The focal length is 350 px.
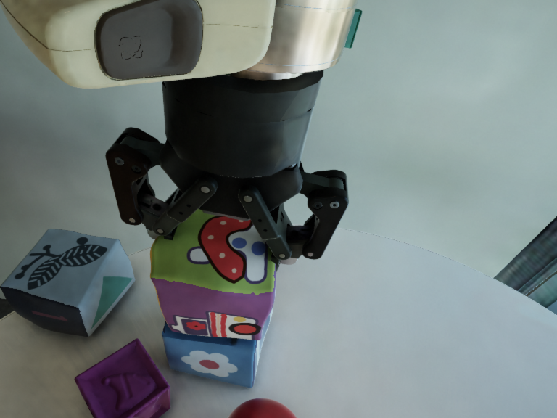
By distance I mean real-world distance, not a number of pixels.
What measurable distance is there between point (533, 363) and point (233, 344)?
376 mm

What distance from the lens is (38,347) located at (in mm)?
340

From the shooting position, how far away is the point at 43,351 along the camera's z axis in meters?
0.338

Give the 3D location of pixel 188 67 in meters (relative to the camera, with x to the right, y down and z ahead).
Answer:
(-0.028, -0.044, 0.111)

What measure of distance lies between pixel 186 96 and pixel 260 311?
6.26 inches

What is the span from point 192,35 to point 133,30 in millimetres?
17

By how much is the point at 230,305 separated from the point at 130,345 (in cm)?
12.8

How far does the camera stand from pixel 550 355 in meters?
0.436

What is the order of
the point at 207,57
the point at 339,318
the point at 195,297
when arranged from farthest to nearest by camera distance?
the point at 339,318
the point at 195,297
the point at 207,57

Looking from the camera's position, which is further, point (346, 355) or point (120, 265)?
point (346, 355)

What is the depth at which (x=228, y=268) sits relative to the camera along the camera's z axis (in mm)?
237

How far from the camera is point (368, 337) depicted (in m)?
0.409

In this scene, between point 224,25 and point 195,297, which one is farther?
point 195,297

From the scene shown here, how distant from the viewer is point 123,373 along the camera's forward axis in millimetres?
291

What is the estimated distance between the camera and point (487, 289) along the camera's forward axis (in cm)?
49.4

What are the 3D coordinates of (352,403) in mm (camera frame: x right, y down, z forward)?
(74, 195, 354)

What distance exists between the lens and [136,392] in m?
0.280
